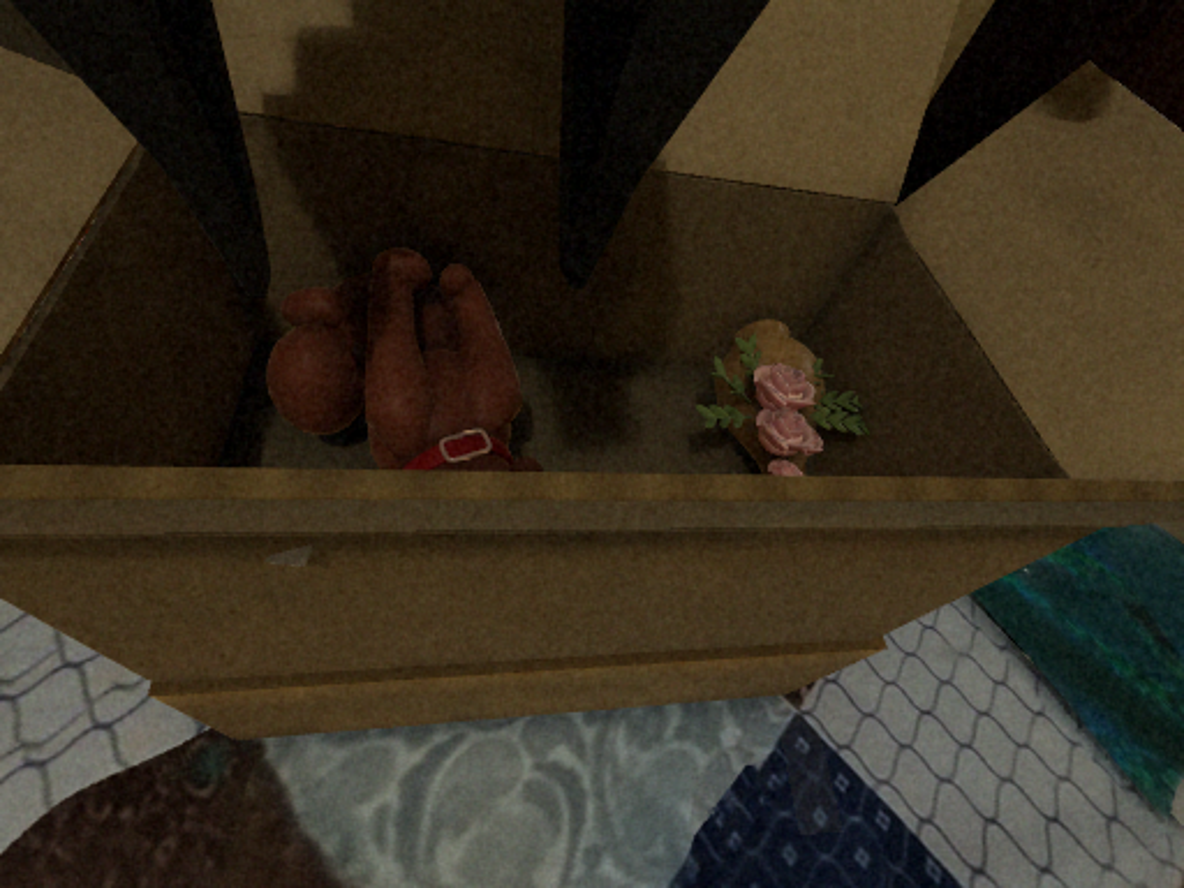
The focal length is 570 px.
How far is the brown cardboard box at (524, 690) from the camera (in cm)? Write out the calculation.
True size ≈ 25.9 cm
Endpoints: (179, 712), (834, 671)
Size in the image = √((834 − 179)² + (712 − 671)²) = 656 px
Depth = focal length × true size / size in the image = 570 × 25.9 / 656 = 22.5 cm
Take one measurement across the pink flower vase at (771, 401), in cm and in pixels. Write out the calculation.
True size ≈ 5.9 cm
Endpoints: (726, 356), (820, 450)
Size in the image = √((820 − 726)² + (450 − 356)²) = 133 px
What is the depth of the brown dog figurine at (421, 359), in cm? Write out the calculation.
True size ≈ 8.3 cm
Endpoints: (268, 359), (512, 359)
Size in the image = 512 − 268 = 244 px
Depth = focal length × true size / size in the image = 570 × 8.3 / 244 = 19.4 cm
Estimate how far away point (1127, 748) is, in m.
0.323
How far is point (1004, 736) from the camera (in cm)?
31.9
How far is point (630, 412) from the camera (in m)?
0.274
